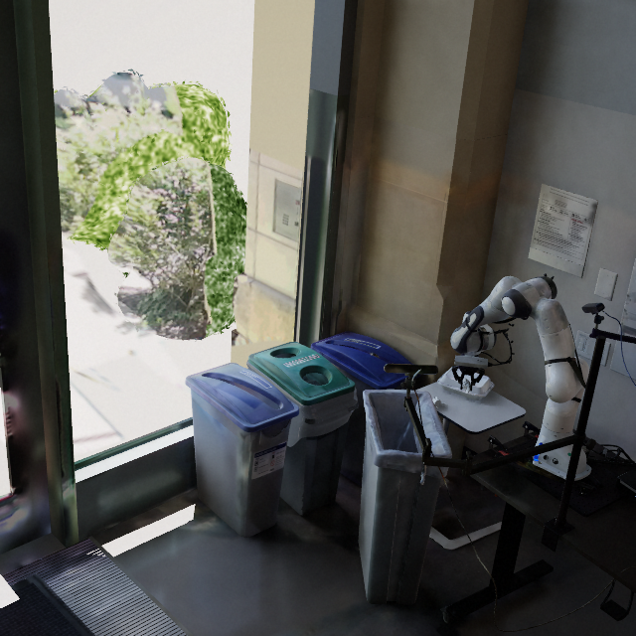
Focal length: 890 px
Assess if the black desk at column 590, row 508 is at a larger distance from the camera than the green lid at column 299, row 389. Answer yes or no.
No
Checking: how far is the blue lidded bin at column 236, row 477 from my camera right now? Use centimetres. Roughly is fine. Answer in a sentence.
In camera coordinates, the blue lidded bin at column 236, row 477 has a depth of 386 cm.
distance camera the spot at pixel column 474, row 597
Use centimetres. Roughly is fine. Answer in a sentence.
The spot at pixel column 474, row 597 is at a depth of 362 cm.
Please verify whether the lens is less than 500 cm from the grey open bin at column 390, row 502. Answer yes or no.
Yes
Estimate, in the real 3D scene, the distance from the black desk at column 590, row 508 to the blue slotted lid at column 257, row 417. Use centimetres. Roughly is fine. Answer in a sentence.
distance from the black desk at column 590, row 508 to the blue slotted lid at column 257, row 417 is roughly 136 cm
Where along the depth axis is the blue slotted lid at column 257, row 417, counting from the camera? Use centimetres. Roughly is fine. Answer in a sentence.
The depth at the blue slotted lid at column 257, row 417 is 369 cm.
Let me know the depth of the spot at pixel column 540, row 141. Use centimetres. Roughly is fine. Answer in a sentence.
Seen from the camera, the spot at pixel column 540, row 141 lies at a depth of 384 cm.
